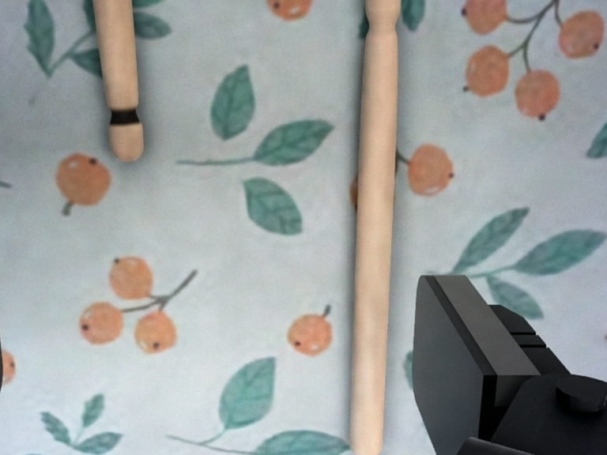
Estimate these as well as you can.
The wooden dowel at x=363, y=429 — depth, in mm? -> ~386 millimetres
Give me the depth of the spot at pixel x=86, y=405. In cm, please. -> ~38.7 centimetres
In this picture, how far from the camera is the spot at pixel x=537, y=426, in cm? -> ~7.6 centimetres
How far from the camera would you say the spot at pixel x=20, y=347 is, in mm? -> ~375 millimetres
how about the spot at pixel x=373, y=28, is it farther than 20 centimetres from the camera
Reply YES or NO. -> YES
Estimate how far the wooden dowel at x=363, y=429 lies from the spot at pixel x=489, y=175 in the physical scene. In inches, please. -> ~5.5 inches
